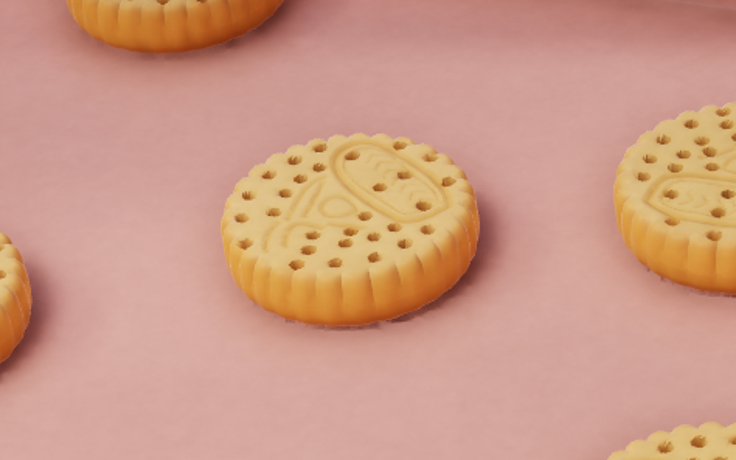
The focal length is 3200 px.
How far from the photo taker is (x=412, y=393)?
58.6cm

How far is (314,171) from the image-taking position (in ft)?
2.047

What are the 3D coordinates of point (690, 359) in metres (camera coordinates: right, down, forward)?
(0.059, 0.024, 0.585)

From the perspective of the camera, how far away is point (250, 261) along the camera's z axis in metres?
0.605

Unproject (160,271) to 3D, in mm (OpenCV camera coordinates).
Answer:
(-40, 8, 624)

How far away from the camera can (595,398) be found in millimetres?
579

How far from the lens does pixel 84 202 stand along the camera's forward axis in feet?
2.115

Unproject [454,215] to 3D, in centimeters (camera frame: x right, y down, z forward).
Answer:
(1.6, -0.3, 60.8)

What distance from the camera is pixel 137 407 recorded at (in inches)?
23.25

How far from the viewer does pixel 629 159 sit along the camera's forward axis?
61.7 centimetres

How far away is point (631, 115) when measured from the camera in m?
0.650

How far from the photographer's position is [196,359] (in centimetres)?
60.0

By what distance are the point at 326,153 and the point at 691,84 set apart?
8.1 cm
